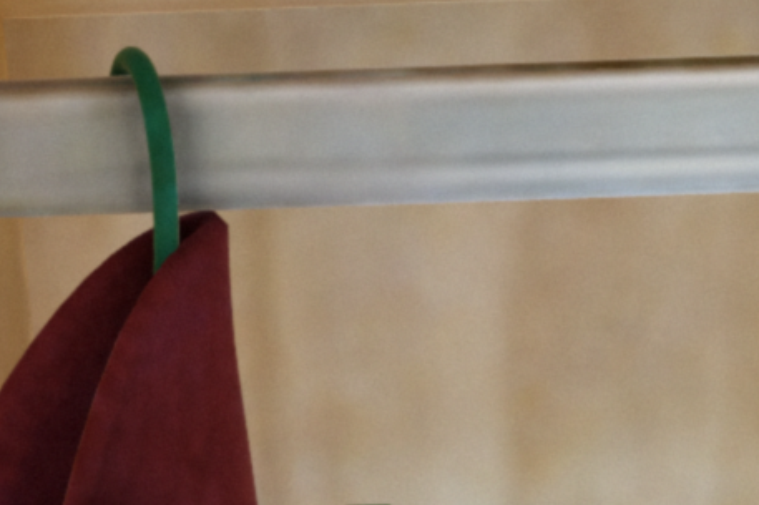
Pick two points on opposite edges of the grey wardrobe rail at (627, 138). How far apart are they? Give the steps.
Physical size ≈ 2.9 cm
Endpoints: (625, 58), (630, 195)
Size in the image = √((630 - 625)² + (195 - 58)²) = 137 px
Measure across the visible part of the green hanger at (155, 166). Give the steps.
Physical size ≈ 4.4 cm
Endpoints: (128, 46), (174, 250)
Size in the image = √((174 - 128)² + (250 - 46)²) = 209 px
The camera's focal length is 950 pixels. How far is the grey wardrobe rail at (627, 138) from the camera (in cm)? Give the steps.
Distance = focal length · physical size / size in the image = 950 · 2.9 / 137 = 20.1 cm
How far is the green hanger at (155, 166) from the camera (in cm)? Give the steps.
Distance = focal length · physical size / size in the image = 950 · 4.4 / 209 = 20.0 cm
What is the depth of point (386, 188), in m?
0.206
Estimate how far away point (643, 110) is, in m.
0.202
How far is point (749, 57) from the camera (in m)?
0.202
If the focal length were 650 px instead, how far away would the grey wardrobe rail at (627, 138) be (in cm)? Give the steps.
Distance = focal length · physical size / size in the image = 650 · 2.9 / 137 = 13.8 cm
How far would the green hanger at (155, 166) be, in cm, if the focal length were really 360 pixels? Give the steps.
Distance = focal length · physical size / size in the image = 360 · 4.4 / 209 = 7.6 cm
